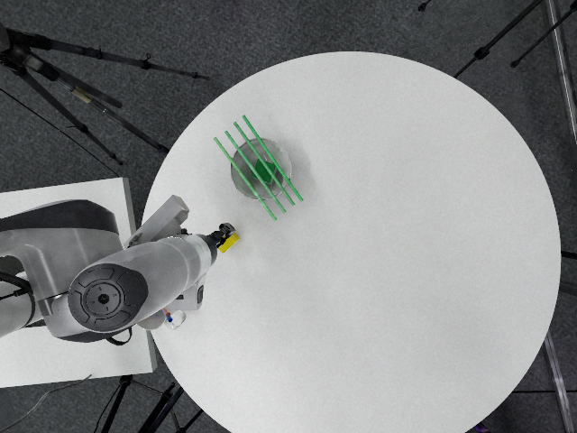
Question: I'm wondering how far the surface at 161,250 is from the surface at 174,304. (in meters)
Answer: roughly 0.144 m

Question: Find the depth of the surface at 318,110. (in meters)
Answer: roughly 0.621 m

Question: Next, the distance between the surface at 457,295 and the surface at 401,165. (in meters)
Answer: roughly 0.400 m

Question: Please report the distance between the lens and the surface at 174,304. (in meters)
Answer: roughly 0.378 m

